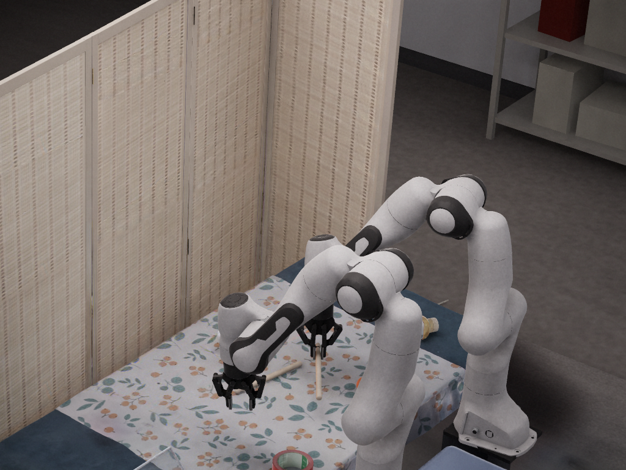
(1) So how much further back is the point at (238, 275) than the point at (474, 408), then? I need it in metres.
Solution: 1.08
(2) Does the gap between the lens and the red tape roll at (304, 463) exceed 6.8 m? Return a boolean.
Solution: False
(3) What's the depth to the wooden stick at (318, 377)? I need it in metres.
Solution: 4.47
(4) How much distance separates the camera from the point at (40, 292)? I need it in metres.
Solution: 4.34
